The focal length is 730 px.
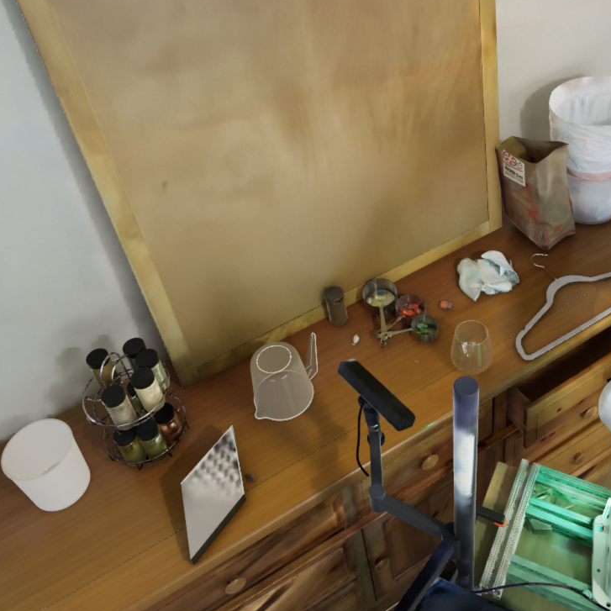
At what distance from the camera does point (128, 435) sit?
150.8 centimetres

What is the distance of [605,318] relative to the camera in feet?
5.388

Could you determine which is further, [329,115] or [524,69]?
[524,69]

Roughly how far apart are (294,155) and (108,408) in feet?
1.979

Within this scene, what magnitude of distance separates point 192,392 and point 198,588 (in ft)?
1.298

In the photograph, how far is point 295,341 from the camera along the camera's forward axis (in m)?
1.742

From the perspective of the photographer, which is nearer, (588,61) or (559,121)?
(559,121)

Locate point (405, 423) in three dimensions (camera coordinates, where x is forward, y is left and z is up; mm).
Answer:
(1266, -170, -196)

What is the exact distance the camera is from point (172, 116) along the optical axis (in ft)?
4.293

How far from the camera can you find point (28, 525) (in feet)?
5.025

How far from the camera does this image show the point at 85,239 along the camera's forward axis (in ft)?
4.832

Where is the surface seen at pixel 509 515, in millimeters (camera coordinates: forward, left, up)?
(1442, -392, -398)

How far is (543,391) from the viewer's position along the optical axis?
72.13 inches

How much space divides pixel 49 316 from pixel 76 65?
56.9 centimetres

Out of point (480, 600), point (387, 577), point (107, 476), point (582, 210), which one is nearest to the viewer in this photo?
point (480, 600)

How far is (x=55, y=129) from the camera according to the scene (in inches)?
51.27

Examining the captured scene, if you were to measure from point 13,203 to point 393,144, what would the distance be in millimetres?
775
